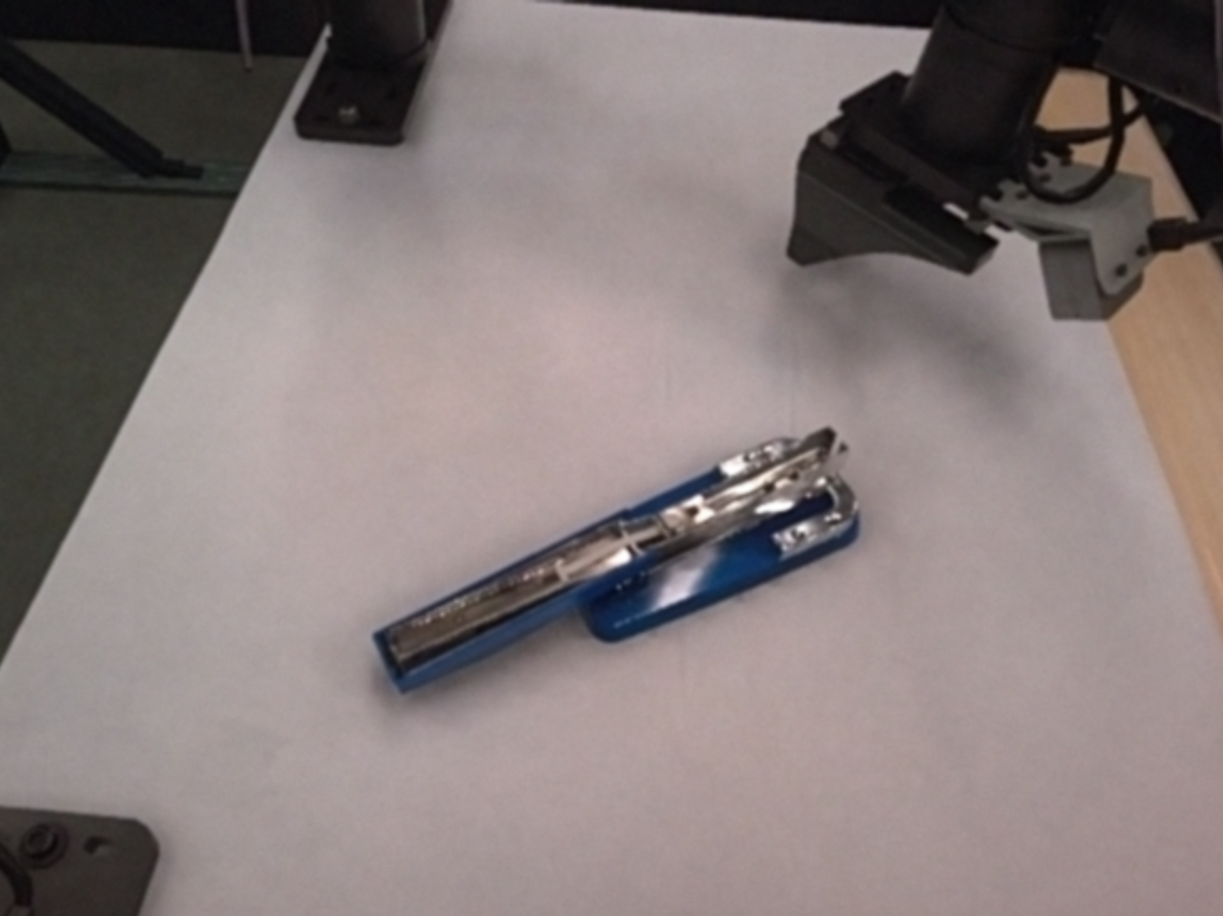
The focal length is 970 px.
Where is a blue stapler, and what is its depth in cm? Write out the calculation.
Position in the image: (687, 546)
Edges: (390, 677), (842, 479)
Span in pixels = √((842 - 390)² + (677 - 479)²) = 493 px
True span ≈ 21.2 cm
Depth = focal length × true span / span in pixels = 970 × 21.2 / 493 = 41.7 cm
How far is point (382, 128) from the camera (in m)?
0.603
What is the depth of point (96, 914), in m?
0.314
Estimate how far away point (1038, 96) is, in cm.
40.1
